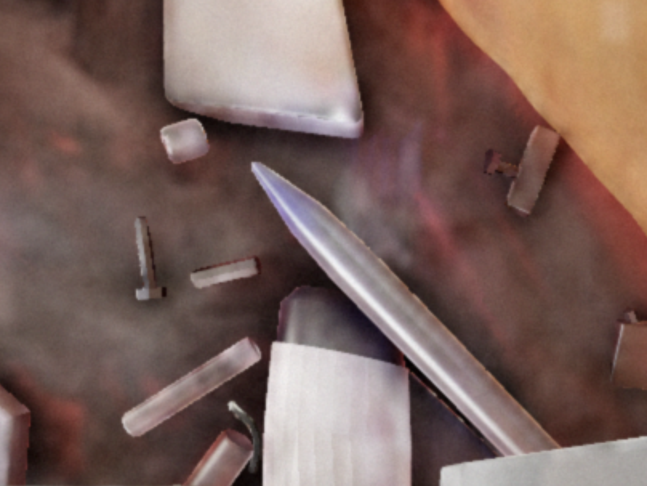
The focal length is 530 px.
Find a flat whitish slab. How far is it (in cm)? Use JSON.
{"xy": [265, 50], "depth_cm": 11.0}
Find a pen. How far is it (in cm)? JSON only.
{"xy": [490, 419], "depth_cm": 10.0}
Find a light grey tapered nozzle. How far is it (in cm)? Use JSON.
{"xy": [340, 372], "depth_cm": 9.8}
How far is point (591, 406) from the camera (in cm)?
12.0
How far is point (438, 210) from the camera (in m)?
0.11
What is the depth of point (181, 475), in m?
0.11
